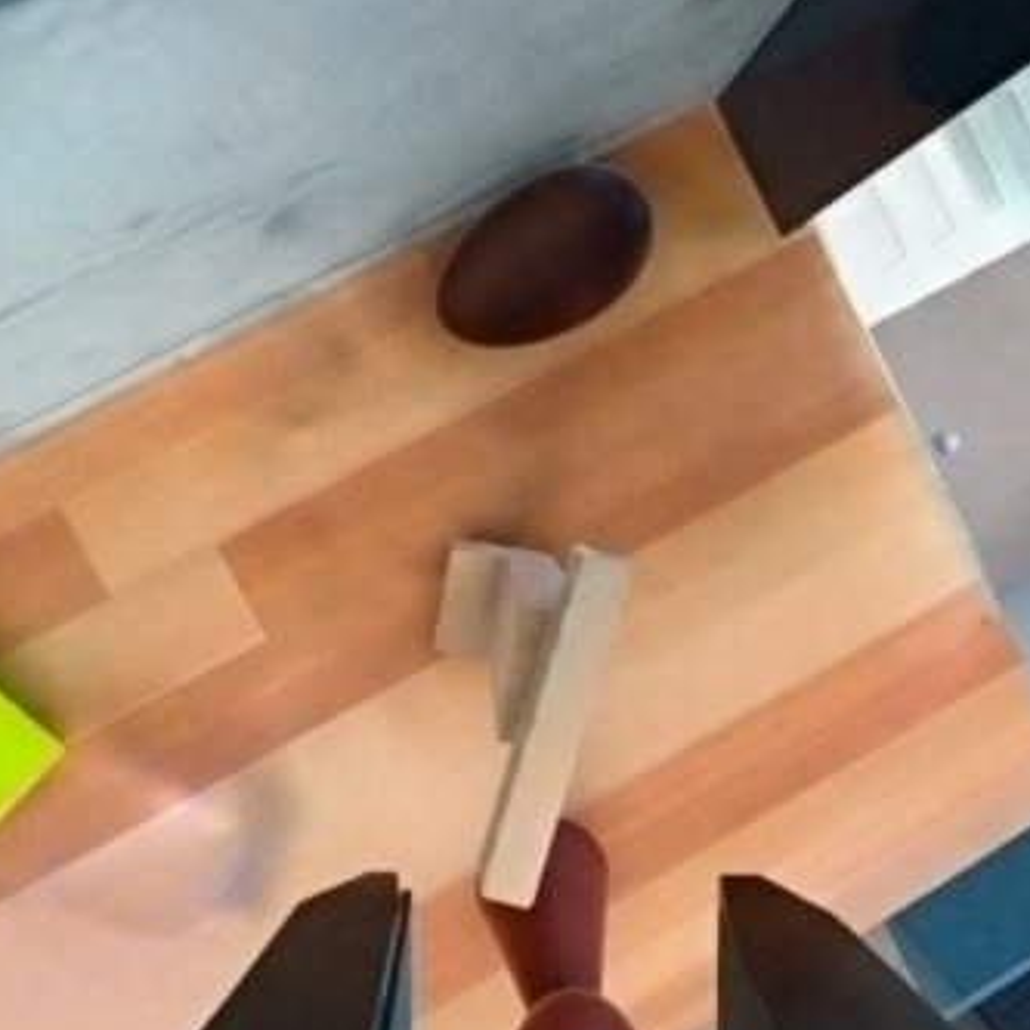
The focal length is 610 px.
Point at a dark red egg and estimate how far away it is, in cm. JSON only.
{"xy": [515, 264], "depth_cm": 13.9}
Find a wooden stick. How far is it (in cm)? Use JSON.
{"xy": [542, 774], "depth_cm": 11.1}
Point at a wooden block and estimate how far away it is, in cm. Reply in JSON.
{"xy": [477, 589], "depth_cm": 16.2}
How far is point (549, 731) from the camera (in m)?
0.111
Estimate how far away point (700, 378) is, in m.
0.182
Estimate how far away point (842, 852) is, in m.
0.186
